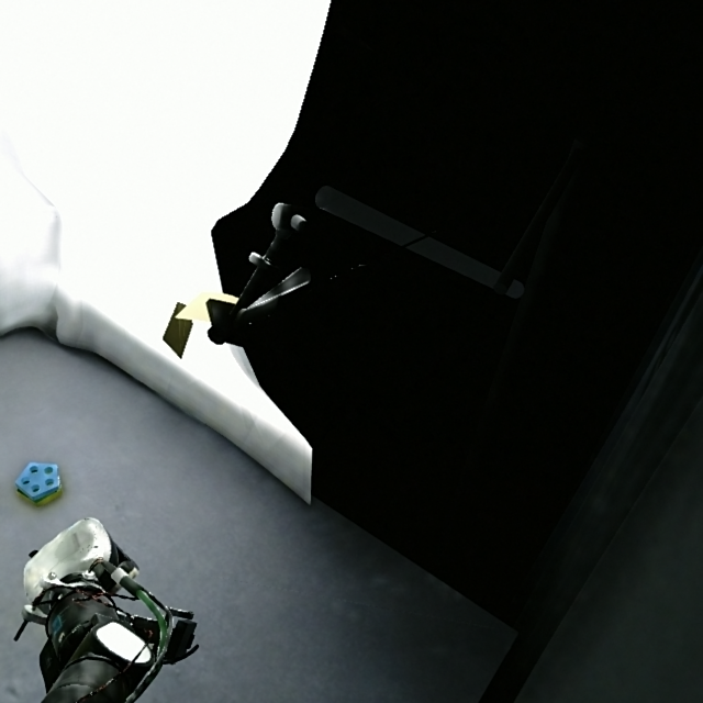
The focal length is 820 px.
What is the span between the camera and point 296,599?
982 millimetres

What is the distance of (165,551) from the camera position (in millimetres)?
1008

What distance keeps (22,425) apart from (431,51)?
32.35 inches

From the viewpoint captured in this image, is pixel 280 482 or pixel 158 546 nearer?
pixel 158 546

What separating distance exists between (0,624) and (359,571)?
41.7 centimetres

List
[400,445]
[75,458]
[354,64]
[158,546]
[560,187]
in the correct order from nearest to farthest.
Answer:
[560,187] < [158,546] < [75,458] < [354,64] < [400,445]

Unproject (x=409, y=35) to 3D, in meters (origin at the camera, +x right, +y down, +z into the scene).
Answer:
(0.086, -0.472, 1.230)

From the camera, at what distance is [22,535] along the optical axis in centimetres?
100.5

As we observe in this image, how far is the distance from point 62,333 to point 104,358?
7.1 centimetres

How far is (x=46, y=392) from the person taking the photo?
1.157 m

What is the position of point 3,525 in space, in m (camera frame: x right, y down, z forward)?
(-0.428, 0.214, 1.011)

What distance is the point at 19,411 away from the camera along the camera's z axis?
3.710ft

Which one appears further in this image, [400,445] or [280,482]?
[400,445]

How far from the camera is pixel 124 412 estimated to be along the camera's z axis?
1.147m

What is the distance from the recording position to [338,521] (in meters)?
1.061

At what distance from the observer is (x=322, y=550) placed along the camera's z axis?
103.0cm

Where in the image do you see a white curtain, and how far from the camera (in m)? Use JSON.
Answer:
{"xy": [230, 399], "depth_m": 1.047}

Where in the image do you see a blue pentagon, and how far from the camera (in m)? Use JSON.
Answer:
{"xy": [26, 475], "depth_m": 1.036}

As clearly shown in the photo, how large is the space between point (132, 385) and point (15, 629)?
0.374 m
